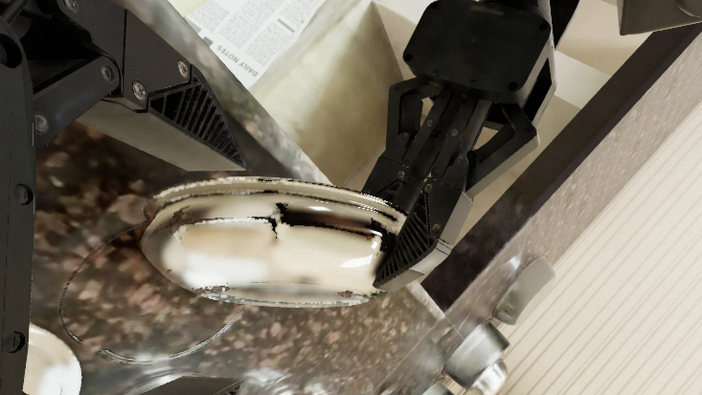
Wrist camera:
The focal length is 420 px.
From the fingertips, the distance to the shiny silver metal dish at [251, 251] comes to 23 millimeters.
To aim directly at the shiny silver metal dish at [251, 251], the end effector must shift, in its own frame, up.
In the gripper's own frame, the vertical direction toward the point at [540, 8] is up.
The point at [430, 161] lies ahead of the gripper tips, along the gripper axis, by 82 millimeters.
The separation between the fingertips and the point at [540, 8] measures 226 millimeters.
